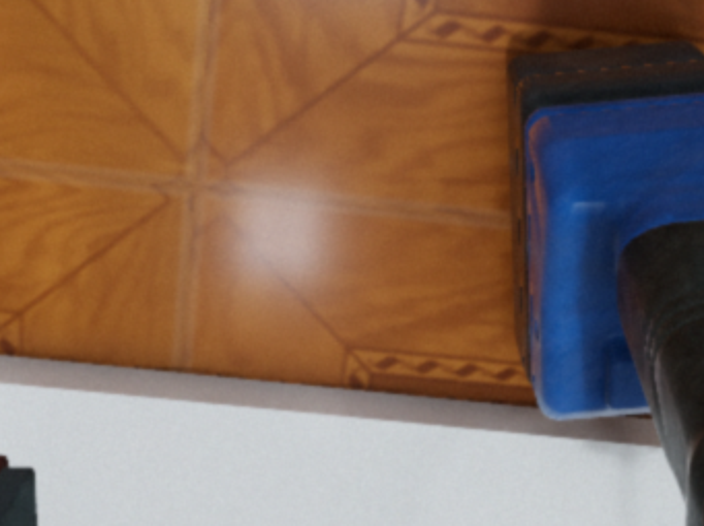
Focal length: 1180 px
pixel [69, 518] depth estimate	50 centimetres
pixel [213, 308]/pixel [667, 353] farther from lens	pixel [213, 308]
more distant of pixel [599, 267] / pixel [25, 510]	pixel [599, 267]
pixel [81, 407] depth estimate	48 centimetres
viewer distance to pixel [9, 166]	45 centimetres
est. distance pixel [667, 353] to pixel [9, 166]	26 centimetres
